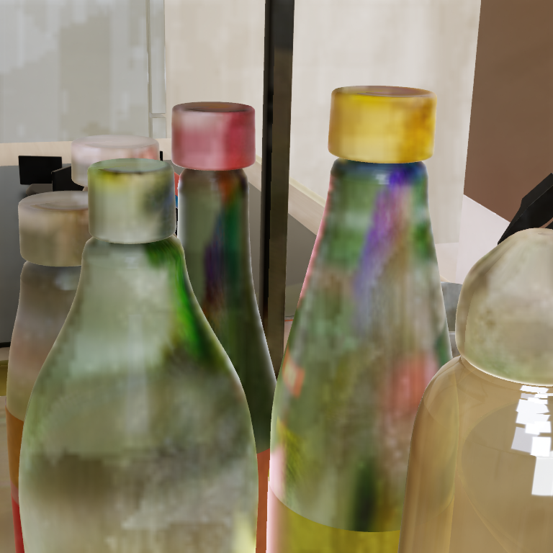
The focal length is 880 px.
Q1. The green bottle at (137, 446) from the point at (392, 263), distance? Roughly is fine.
A1. 0.09 meters

Q2. distance the point at (176, 160) and the point at (317, 428)
Roughly is fine.
A2. 0.11 meters

Q3. How do the point at (16, 452) and the point at (317, 428) compare, which is closer to the camera?
A3. The point at (317, 428)

Q4. Report the depth value at the green bottle at (137, 446). Roughly is fine.
A4. 0.24 meters

Q5. Hey, which is nearer the camera, the point at (167, 374) or the point at (176, 160)?
A5. The point at (167, 374)

Q6. Quick one: depth of the point at (392, 263)? Roughly is fine.
A6. 0.27 meters

